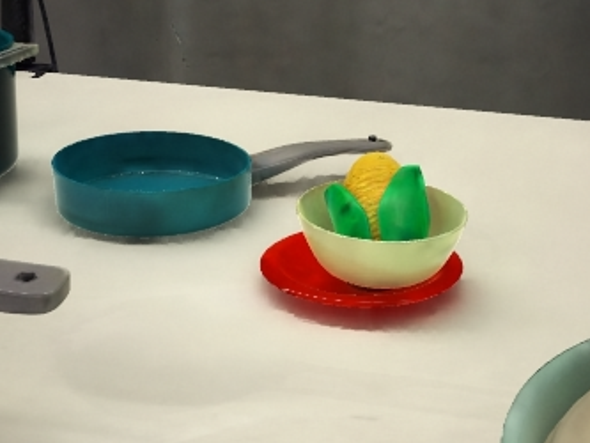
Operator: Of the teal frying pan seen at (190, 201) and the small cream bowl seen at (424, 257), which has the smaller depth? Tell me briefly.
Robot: Pretty sure it's the small cream bowl.
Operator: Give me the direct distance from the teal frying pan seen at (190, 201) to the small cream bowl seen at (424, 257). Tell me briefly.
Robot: They're about 15.5 cm apart.
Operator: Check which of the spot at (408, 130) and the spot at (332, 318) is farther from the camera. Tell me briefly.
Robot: The more distant is the spot at (408, 130).
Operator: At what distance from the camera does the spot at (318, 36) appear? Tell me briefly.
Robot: 116.9 cm from the camera.
